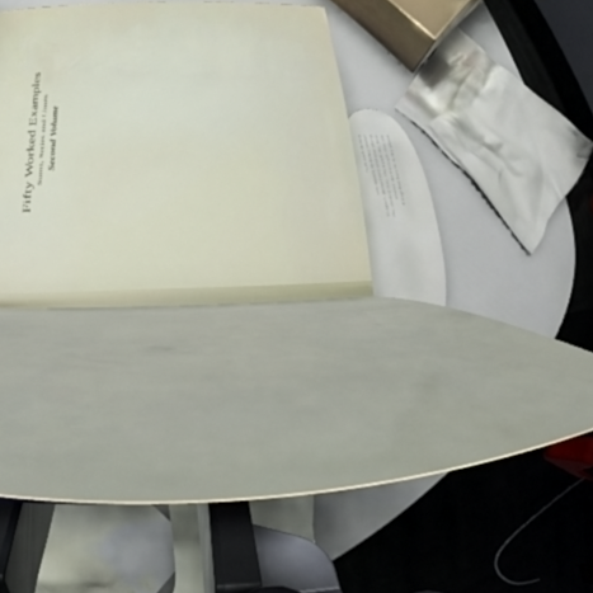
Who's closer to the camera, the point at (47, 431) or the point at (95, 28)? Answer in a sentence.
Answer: That's the point at (47, 431).
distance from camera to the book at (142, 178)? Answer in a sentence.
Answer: It's about 24.1 cm away.
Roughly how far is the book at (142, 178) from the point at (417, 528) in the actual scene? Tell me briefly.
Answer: Estimated: 106.4 cm.
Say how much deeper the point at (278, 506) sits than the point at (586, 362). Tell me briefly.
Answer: Just about 15.9 cm.
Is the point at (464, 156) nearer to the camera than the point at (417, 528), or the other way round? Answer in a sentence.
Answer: The point at (464, 156) is closest.
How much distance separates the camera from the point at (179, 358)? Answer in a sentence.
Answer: It's about 12.4 cm away.
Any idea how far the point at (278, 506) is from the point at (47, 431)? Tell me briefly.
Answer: Around 22.5 cm.
